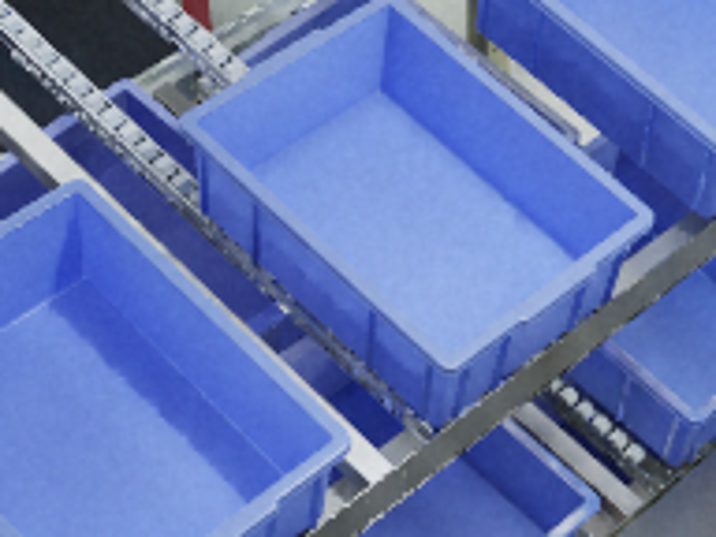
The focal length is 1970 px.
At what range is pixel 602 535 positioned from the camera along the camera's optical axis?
298.6 centimetres

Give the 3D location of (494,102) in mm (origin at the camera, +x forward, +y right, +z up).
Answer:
(2523, 174, 212)

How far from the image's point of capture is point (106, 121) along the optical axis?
8.717 feet

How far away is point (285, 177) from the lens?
2.615 m

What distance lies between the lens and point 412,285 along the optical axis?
252.2 cm

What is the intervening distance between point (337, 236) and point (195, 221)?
0.609ft

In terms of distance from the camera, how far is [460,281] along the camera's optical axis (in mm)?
2531

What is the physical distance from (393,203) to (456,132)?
129mm

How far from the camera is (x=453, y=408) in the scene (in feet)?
7.830

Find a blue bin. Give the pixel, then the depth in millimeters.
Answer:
(449,184), 2626 millimeters

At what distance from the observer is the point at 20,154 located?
261.9 centimetres

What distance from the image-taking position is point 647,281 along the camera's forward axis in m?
2.546

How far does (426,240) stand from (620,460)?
0.670 metres

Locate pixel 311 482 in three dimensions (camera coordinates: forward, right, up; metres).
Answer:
(2.216, -0.052, -0.240)
